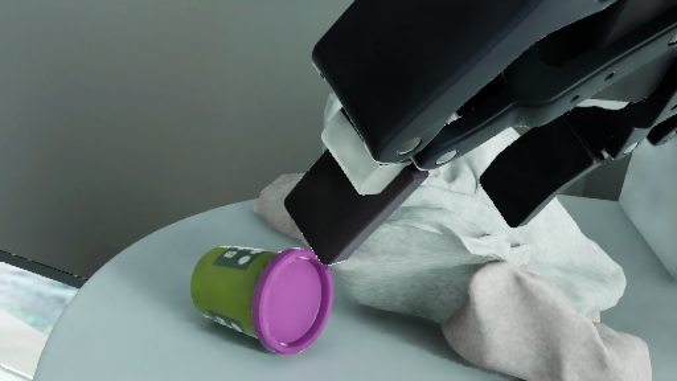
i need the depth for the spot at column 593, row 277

It's roughly 448 millimeters from the lens.

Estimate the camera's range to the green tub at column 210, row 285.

Around 387 millimeters.

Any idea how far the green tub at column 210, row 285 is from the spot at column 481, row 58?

273 millimeters

